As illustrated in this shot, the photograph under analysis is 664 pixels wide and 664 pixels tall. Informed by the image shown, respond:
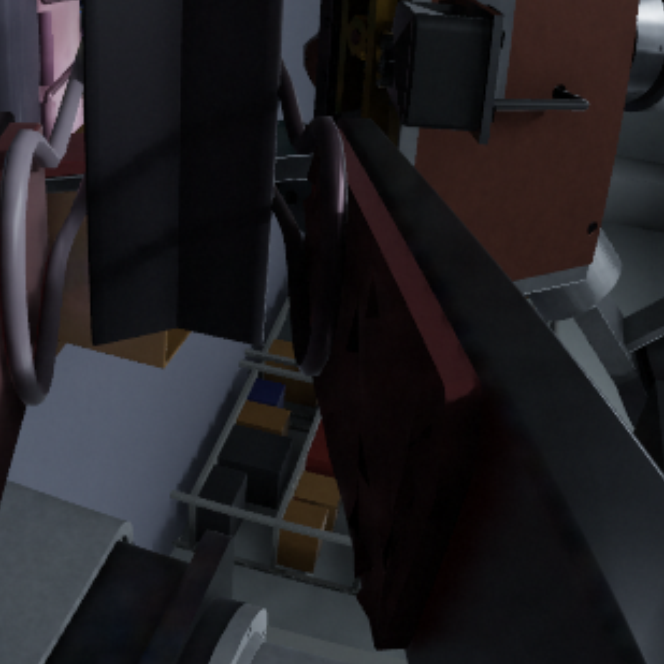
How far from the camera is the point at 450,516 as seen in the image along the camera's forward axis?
42 millimetres

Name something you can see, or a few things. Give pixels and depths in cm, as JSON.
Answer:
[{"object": "black binder clip", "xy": [153, 9], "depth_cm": 8.1}]

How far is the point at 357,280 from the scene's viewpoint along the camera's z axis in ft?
0.183

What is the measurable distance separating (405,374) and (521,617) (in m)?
0.016

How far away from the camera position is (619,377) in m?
0.663

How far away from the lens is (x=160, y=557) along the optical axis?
41.1cm

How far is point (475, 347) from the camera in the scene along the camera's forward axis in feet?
0.137

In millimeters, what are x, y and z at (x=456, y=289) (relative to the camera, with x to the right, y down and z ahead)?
(7, -2, 47)

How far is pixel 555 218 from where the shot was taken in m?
0.234

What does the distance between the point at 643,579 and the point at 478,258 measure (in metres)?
0.026

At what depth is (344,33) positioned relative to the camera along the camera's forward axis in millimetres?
192

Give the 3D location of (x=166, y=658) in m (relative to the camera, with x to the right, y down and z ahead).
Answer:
(-0.070, 0.154, 0.350)

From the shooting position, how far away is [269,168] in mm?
90

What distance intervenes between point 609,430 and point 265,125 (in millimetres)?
62
